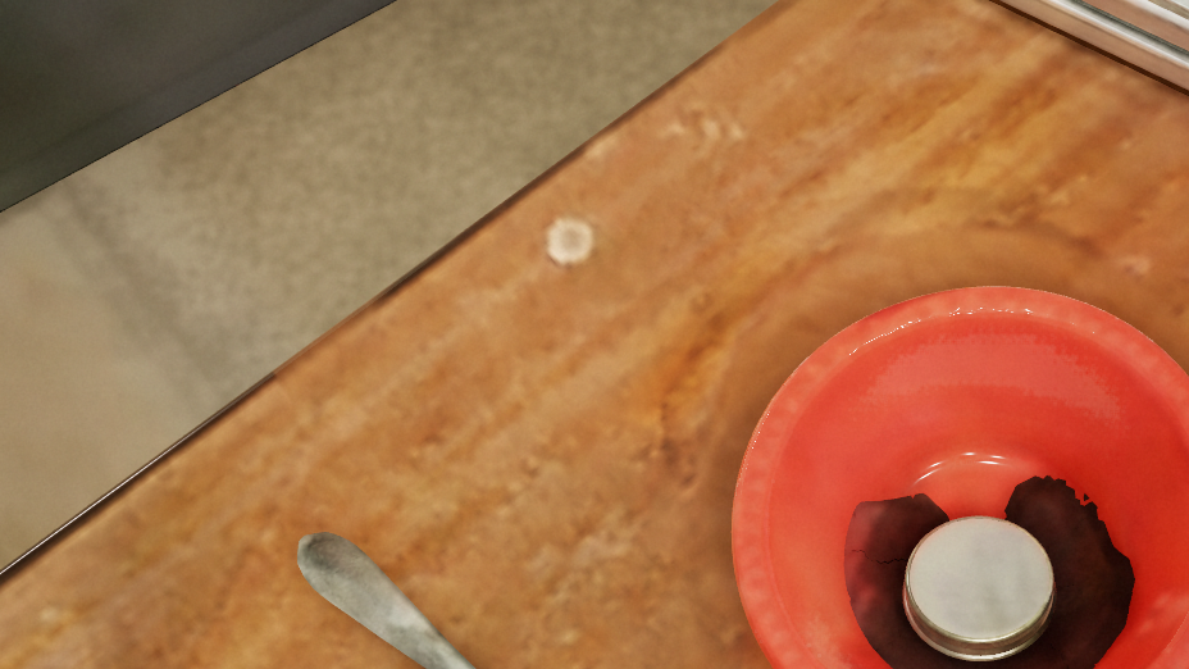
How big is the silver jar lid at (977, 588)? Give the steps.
Physical size ≈ 4.4 cm
Edges: (903, 588), (1055, 588)
Size in the image = 1055 - 903 = 152 px
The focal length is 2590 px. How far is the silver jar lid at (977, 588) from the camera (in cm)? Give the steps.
Depth = focal length × physical size / size in the image = 2590 × 4.4 / 152 = 75.0 cm
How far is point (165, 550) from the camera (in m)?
0.807
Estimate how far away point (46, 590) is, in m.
0.806
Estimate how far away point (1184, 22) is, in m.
0.796
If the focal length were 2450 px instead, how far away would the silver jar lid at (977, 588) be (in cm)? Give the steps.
Depth = focal length × physical size / size in the image = 2450 × 4.4 / 152 = 70.9 cm
